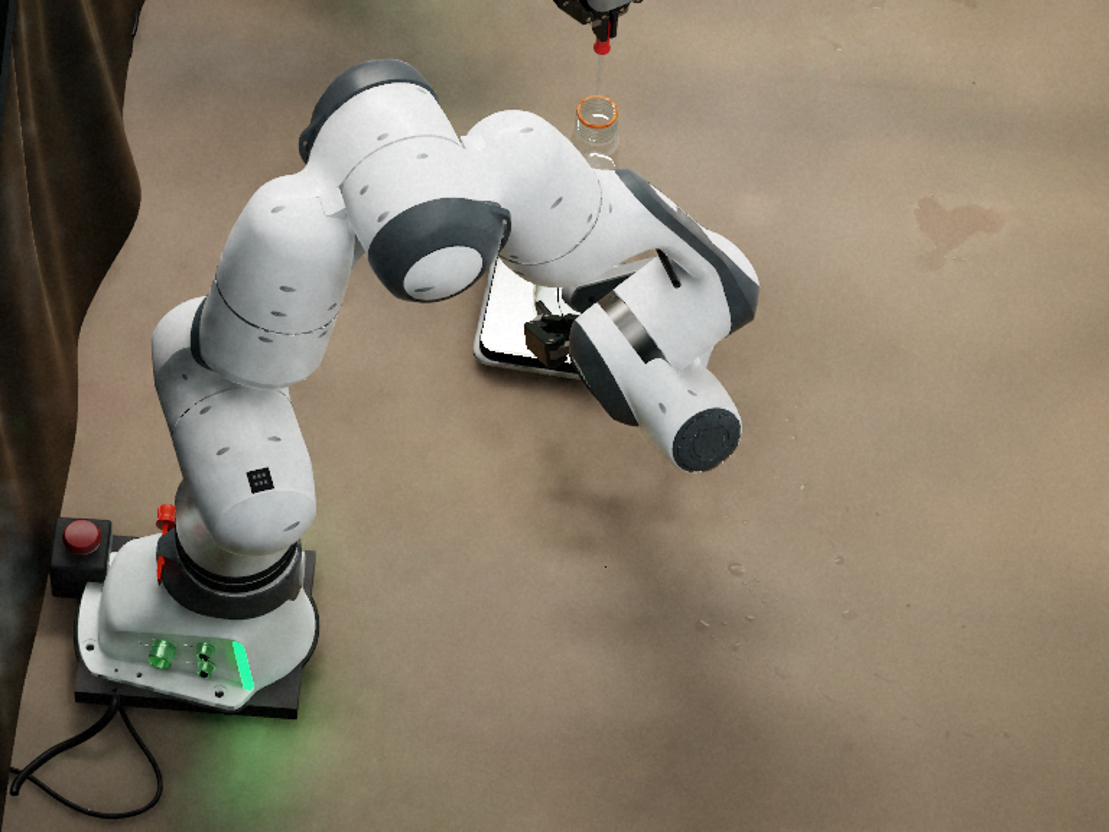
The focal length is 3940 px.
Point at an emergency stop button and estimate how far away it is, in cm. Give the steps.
Position in the image: (84, 543)
Opposite edges: (50, 556), (109, 560)
Apparent size = sqrt((109 - 50)**2 + (560 - 556)**2) = 59 px
Real size ~ 5.6 cm
Distance = focal length * real size / apparent size = 3940 * 5.6 / 59 = 374.0 cm
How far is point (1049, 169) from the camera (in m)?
4.141
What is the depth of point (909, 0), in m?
4.265
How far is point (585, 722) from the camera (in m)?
3.736
